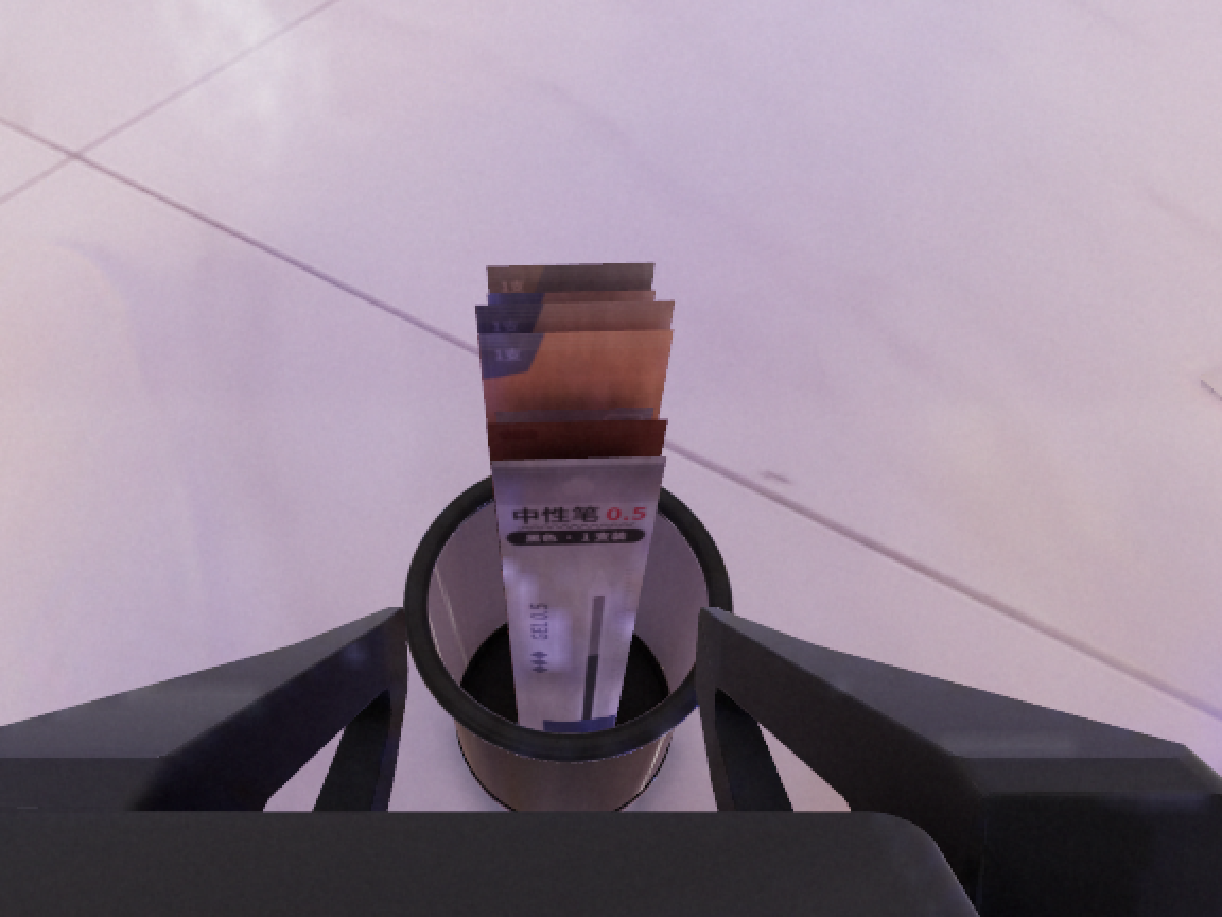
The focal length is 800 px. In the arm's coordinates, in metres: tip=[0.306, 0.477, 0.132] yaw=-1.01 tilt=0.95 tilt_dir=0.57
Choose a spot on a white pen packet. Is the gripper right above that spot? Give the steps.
White pen packet: pixel (592, 555)
Where the gripper would land: (552, 853)
Offset right in the image ≈ 0.008 m
Offset up in the image ≈ 0.030 m
Image right, in the arm's axes = (cos(yaw), sin(yaw)) = (cos(-1.01), sin(-1.01)) = (0.532, -0.847)
Image up, in the arm's axes = (-sin(yaw), cos(yaw)) = (0.847, 0.532)
Move = offset right · image right + offset up · image up = 0.008 · (0.532, -0.847) + 0.030 · (0.847, 0.532) = (0.030, 0.009) m
Target = tip + move = (0.306, 0.477) + (0.030, 0.009) = (0.336, 0.486) m
Length of the move = √(0.030² + 0.009²) = 0.031 m
Lined up (within 0.02 m)? 0.031 ≥ 0.02, so no
